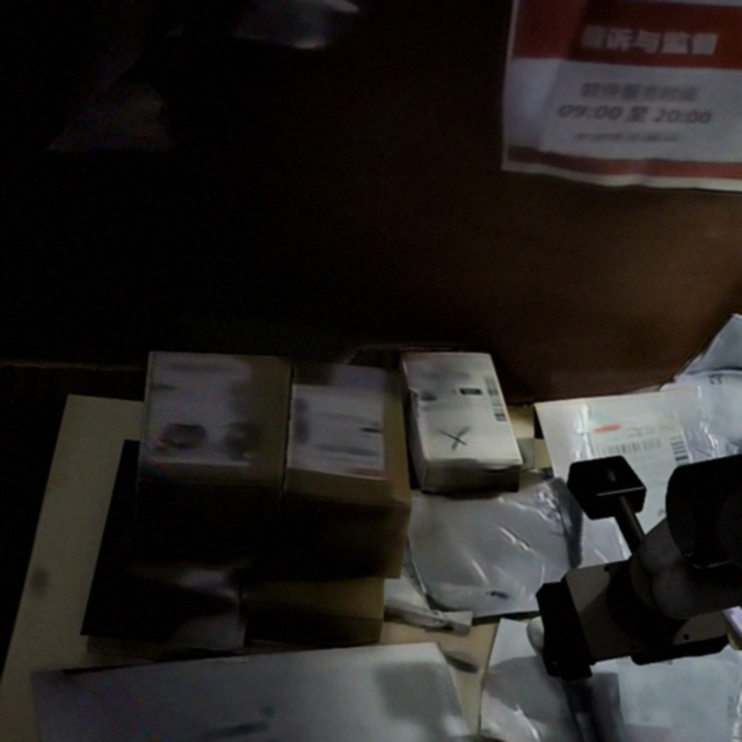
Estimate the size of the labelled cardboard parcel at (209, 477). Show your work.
True size: about 16.8 cm
Opposite edges: (203, 563), (219, 354)
Size in pixels = sqrt((219 - 203)^2 + (563 - 354)^2) = 210 px
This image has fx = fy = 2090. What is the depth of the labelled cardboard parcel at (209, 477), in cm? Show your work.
Distance = focal length * true size / size in pixels = 2090 * 16.8 / 210 = 167.2 cm
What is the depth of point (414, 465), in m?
1.653
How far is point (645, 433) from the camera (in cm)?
167.0
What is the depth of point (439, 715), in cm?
151.5
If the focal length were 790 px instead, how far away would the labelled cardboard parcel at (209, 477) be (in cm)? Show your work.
Distance = focal length * true size / size in pixels = 790 * 16.8 / 210 = 63.2 cm
